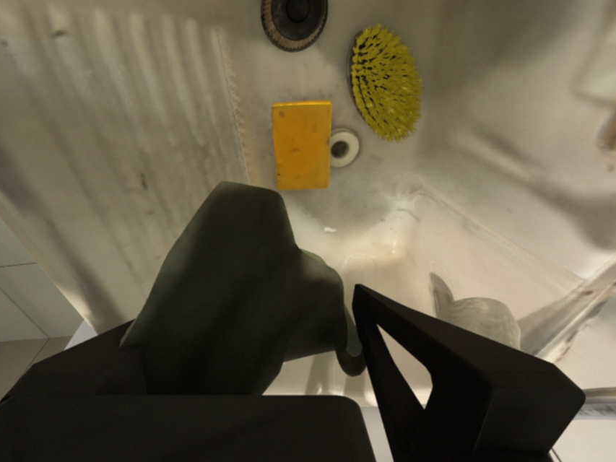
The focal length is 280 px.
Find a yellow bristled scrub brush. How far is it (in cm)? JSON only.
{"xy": [381, 73], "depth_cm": 30.4}
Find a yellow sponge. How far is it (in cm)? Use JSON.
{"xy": [305, 121], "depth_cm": 33.4}
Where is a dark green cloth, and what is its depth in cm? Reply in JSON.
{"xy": [224, 317], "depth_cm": 8.7}
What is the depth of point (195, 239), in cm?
7.7
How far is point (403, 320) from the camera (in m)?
0.09
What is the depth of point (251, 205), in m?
0.09
